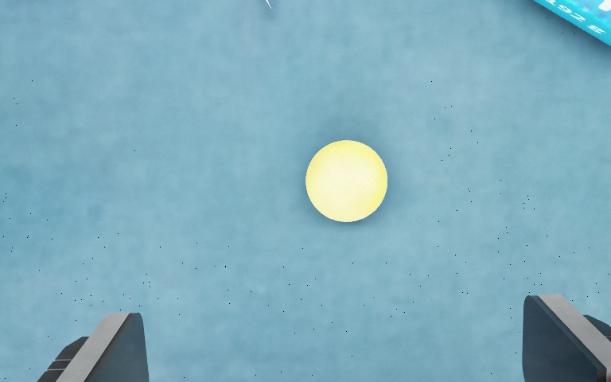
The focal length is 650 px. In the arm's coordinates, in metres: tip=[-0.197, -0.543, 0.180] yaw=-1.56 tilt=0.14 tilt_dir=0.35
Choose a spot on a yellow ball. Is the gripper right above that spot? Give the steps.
Yellow ball: at (338, 175)
Where the gripper would land: (337, 212)
Gap right in the picture ≈ 0.001 m
Gap up in the picture ≈ 0.023 m
Picture right, in the arm's axes = (cos(yaw), sin(yaw)) = (cos(-1.56), sin(-1.56)) = (0.011, -1.000)
Picture up, in the arm's axes = (-sin(yaw), cos(yaw)) = (1.000, 0.011)
Move = gap right × picture right + gap up × picture up = 0.001 × (0.011, -1.000) + 0.023 × (1.000, 0.011) = (0.023, -0.001) m
New position = tip + move = (-0.197, -0.543) + (0.023, -0.001) = (-0.174, -0.544) m
Length of the move = √(0.023² + (-0.001)²) = 0.023 m
Lined up (within 0.02 m)? 0.023 ≥ 0.02, so no
